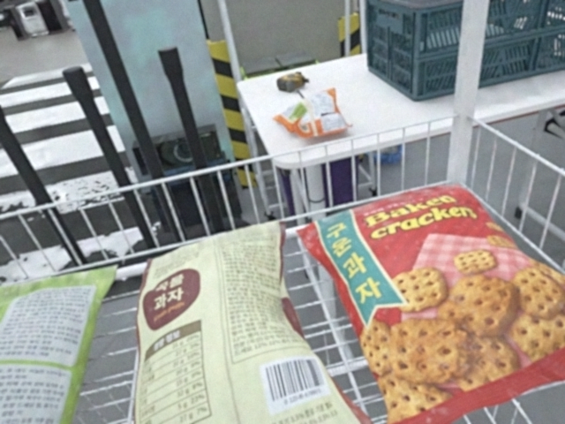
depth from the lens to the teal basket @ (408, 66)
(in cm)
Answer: 92.1 cm.
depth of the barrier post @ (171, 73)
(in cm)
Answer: 140.4 cm.
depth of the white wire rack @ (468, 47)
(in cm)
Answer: 35.1 cm.
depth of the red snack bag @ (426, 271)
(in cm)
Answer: 28.7 cm.
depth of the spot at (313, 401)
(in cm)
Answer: 23.3 cm.
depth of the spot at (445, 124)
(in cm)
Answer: 80.6 cm.
